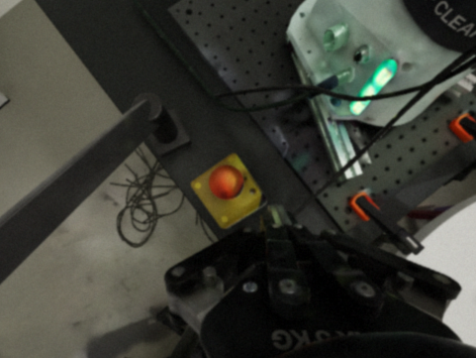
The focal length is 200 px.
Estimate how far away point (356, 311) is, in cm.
6.4
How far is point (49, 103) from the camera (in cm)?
109.9
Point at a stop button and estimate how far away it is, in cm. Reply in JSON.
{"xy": [217, 191], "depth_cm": 22.2}
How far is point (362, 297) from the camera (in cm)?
6.5
